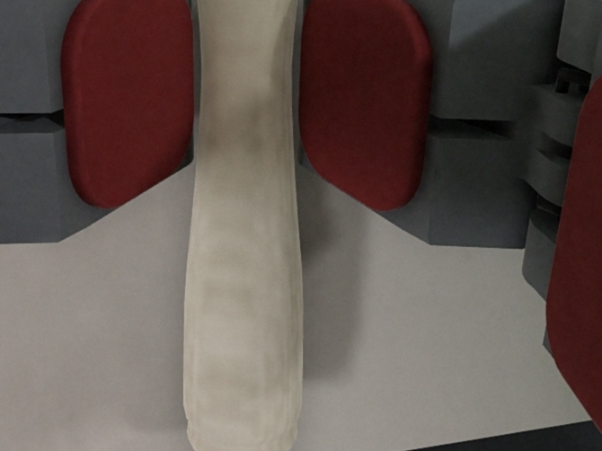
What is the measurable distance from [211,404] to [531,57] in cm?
8.1

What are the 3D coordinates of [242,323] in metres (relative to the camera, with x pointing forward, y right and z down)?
(0.131, -0.010, 0.017)

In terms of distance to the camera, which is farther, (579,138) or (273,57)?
(273,57)

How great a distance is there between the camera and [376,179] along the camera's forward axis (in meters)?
0.11

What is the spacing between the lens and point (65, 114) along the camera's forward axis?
3.83 inches

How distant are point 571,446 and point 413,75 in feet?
1.47

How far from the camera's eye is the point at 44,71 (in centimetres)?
9.3

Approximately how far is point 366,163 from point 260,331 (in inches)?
1.49

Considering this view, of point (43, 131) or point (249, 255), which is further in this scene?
point (249, 255)

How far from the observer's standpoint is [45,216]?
101 millimetres

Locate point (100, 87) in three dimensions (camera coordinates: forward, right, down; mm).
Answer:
(100, -27, -18)

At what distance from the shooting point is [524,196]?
104mm

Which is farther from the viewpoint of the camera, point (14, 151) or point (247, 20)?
point (247, 20)

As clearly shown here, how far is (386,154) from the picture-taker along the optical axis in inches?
4.21

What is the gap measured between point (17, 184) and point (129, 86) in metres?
0.02

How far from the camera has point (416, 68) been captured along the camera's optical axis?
0.321 ft

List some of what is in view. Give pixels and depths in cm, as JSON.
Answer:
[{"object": "awl", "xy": [255, 19], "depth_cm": 11.7}]

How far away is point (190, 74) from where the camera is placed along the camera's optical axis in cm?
12.2
